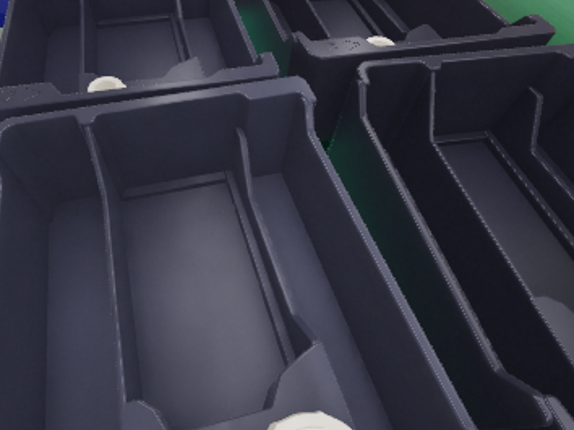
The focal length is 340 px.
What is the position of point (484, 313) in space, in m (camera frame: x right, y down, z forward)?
(0.120, 0.065, 0.243)

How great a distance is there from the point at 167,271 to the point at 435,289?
0.529 feet

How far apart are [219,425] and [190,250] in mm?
124

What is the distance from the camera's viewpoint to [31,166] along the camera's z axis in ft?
0.676

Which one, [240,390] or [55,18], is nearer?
[240,390]

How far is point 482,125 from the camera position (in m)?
0.349

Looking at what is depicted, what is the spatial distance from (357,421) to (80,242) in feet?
0.704

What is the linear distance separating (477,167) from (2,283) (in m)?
0.359

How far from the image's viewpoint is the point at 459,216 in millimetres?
256

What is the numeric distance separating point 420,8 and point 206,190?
0.334 m

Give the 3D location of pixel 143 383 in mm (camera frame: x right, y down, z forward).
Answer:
(-86, 100, 182)

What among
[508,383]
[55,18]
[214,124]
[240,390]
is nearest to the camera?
[508,383]

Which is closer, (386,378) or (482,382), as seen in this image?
(482,382)

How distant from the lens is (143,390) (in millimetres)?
180

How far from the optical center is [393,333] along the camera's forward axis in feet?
0.593

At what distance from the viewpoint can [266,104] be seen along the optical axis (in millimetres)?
235

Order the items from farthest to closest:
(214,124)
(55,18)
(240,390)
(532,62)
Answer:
1. (55,18)
2. (532,62)
3. (214,124)
4. (240,390)

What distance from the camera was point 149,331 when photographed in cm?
20.0

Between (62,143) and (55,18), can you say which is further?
(55,18)

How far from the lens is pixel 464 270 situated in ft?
0.838

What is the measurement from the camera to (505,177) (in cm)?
33.1

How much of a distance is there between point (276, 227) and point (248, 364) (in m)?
0.102

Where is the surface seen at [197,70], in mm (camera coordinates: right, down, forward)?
(-81, -120, 293)
